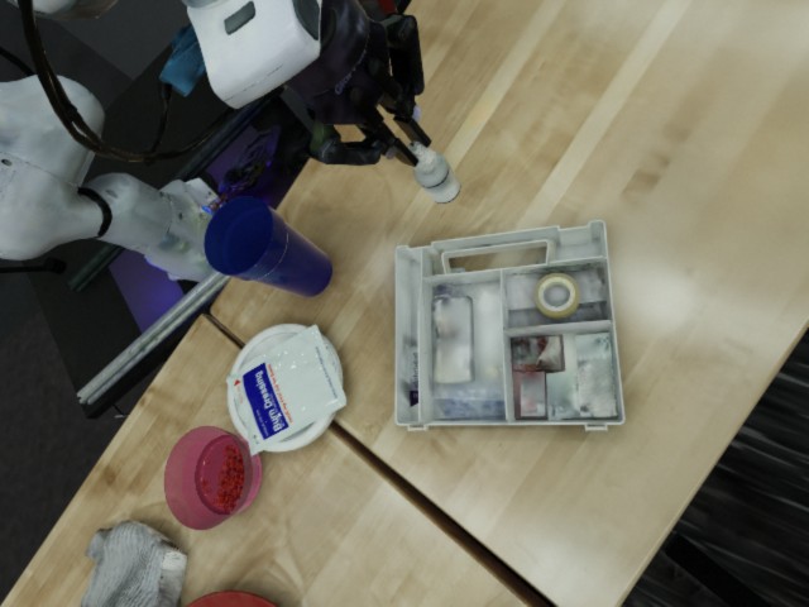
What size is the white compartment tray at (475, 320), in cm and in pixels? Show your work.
Actual span ≈ 23.1 cm
Edges: (395, 346), (615, 324)
Span in pixels = √((615 − 395)² + (346 − 324)²) = 221 px
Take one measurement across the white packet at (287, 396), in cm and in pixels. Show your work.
Actual span ≈ 10.6 cm
Edges: (264, 353), (304, 427)
Span in pixels = √((304 − 264)² + (427 − 353)²) = 84 px
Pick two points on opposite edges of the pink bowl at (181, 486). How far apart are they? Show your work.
Actual span ≈ 11.7 cm
Edges: (175, 443), (242, 510)
Span in pixels = √((242 − 175)² + (510 − 443)²) = 95 px
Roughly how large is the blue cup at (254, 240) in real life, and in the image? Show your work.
Actual span ≈ 15.7 cm
Edges: (208, 224), (332, 269)
Span in pixels = √((332 − 208)² + (269 − 224)²) = 132 px
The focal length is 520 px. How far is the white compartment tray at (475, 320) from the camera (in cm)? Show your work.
Depth = focal length × actual span ÷ span in pixels = 520 × 23.1 ÷ 221 = 54.4 cm
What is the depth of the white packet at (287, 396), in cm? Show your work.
Depth = focal length × actual span ÷ span in pixels = 520 × 10.6 ÷ 84 = 65.6 cm
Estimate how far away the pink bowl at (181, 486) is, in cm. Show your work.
Depth = focal length × actual span ÷ span in pixels = 520 × 11.7 ÷ 95 = 64.0 cm
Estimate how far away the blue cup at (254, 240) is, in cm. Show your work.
Depth = focal length × actual span ÷ span in pixels = 520 × 15.7 ÷ 132 = 61.8 cm
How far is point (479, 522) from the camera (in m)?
0.539
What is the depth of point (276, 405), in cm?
61.4
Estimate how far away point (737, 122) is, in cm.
53.8
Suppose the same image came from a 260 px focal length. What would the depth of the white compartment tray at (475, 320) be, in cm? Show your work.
Depth = focal length × actual span ÷ span in pixels = 260 × 23.1 ÷ 221 = 27.2 cm
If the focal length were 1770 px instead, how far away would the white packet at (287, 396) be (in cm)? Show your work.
Depth = focal length × actual span ÷ span in pixels = 1770 × 10.6 ÷ 84 = 223.4 cm
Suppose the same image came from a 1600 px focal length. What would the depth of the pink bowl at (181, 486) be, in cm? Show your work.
Depth = focal length × actual span ÷ span in pixels = 1600 × 11.7 ÷ 95 = 197.1 cm
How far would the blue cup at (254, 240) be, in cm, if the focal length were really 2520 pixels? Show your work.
Depth = focal length × actual span ÷ span in pixels = 2520 × 15.7 ÷ 132 = 299.7 cm
